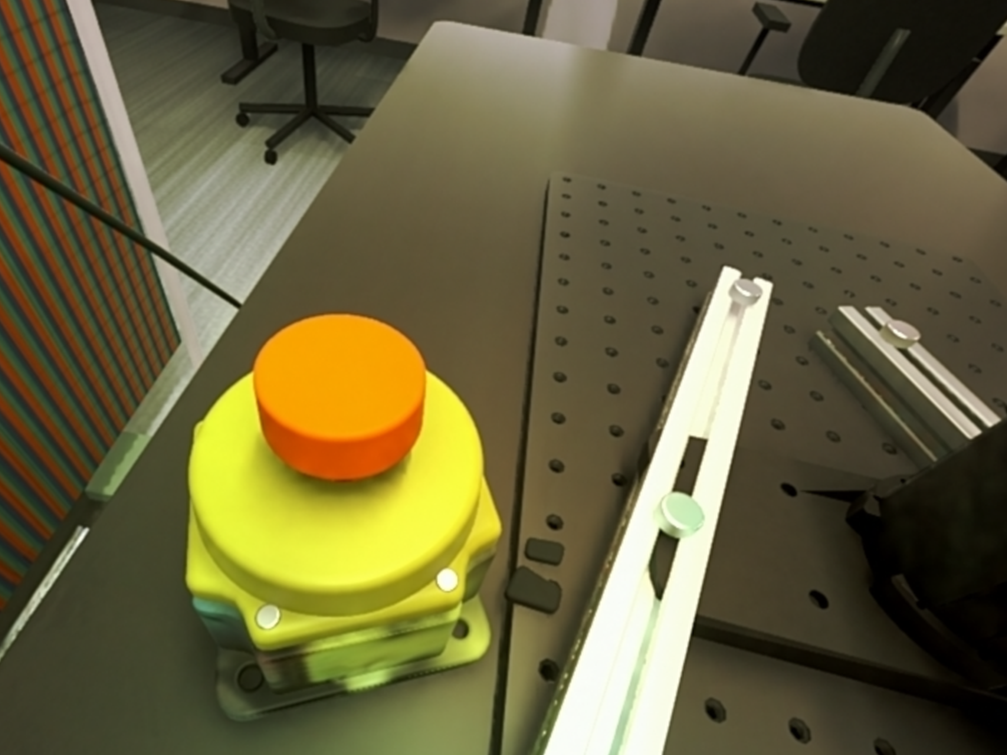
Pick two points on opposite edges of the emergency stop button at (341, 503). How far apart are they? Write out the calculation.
Physical size: about 7.8 cm
Edge pixels: (188, 542), (483, 468)
Apparent size = sqrt((483 - 188)^2 + (542 - 468)^2) = 304 px
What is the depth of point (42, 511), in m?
0.84
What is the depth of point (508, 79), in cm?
52.9
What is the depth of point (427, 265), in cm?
30.3
